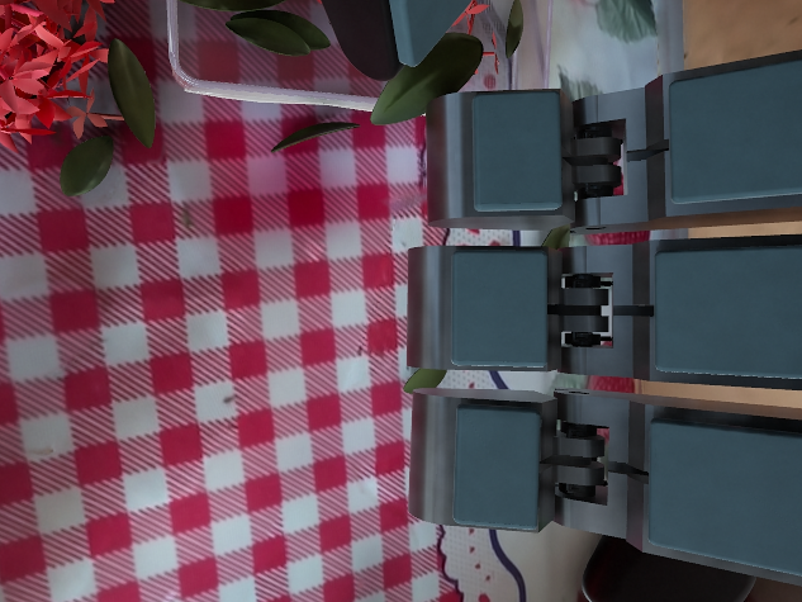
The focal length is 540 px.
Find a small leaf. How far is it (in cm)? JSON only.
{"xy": [80, 175], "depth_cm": 13.4}
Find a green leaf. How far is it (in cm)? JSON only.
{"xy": [297, 136], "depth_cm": 15.5}
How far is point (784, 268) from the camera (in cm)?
8.9
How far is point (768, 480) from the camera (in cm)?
8.7
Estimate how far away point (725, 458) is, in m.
0.090
